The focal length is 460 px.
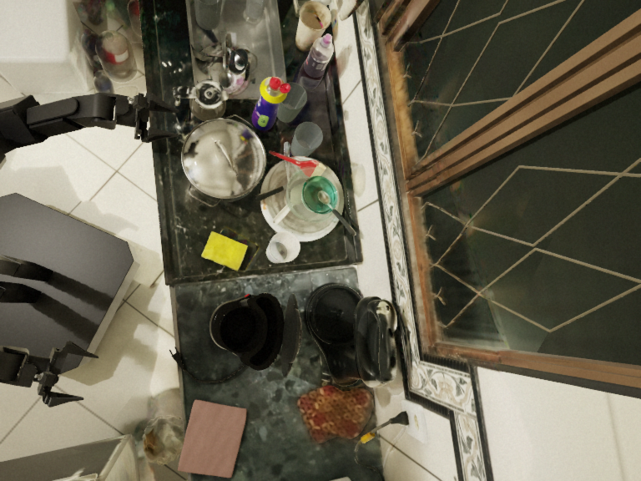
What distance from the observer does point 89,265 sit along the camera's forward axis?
192.8 cm

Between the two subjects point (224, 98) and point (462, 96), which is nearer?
point (462, 96)

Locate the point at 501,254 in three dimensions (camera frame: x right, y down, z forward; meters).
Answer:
(0.330, 0.025, 0.834)

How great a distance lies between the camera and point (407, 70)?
3.590 feet

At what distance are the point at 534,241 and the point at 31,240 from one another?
1921 millimetres

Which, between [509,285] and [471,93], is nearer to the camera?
[509,285]

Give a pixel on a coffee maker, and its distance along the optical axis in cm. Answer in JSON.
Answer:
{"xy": [249, 321], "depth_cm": 118.5}

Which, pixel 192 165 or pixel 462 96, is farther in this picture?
pixel 192 165

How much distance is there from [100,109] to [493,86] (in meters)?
0.883

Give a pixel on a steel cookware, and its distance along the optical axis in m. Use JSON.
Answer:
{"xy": [230, 168], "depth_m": 1.265}

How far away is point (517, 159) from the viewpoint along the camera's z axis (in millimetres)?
770

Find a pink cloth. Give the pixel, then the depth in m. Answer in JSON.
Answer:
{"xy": [209, 434], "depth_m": 1.275}

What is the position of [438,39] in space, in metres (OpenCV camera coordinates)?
(0.250, -0.425, 0.967)

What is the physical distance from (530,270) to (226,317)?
706mm

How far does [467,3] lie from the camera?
859mm

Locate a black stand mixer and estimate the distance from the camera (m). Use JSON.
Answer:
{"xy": [344, 332], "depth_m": 1.385}

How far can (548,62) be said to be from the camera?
68.4cm

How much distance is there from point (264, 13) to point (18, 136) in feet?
3.098

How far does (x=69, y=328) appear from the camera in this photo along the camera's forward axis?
73.91 inches

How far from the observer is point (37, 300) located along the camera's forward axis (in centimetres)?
186.3

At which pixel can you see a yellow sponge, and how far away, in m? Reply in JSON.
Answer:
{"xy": [219, 251], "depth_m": 1.351}

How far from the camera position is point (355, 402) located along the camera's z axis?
1.391 meters
